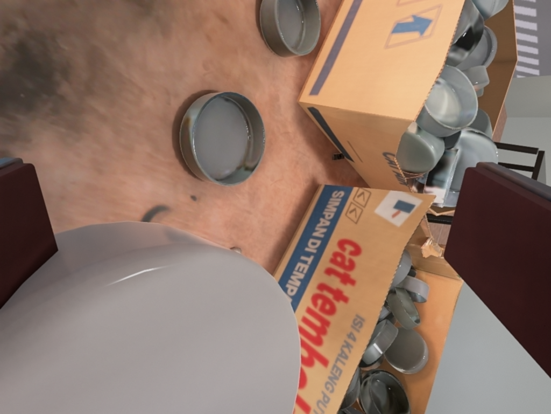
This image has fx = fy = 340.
Estimate the distance from the camera to the large open grey cap at (222, 156). 457 millimeters or so.
What depth would a depth sensor at the camera report for the spot at (249, 132)? About 482 millimeters.
What distance separates the spot at (374, 6) from the camera? It's 534 millimeters away.
The spot at (241, 379) is how far from the camera? Looks like 102 millimeters.
the depth at the spot at (265, 295)? I'd say 104 millimeters.
i need the depth for the spot at (378, 1) 534 millimeters or so.
nearer the camera? the spot at (381, 207) or the spot at (474, 191) The spot at (474, 191) is closest.
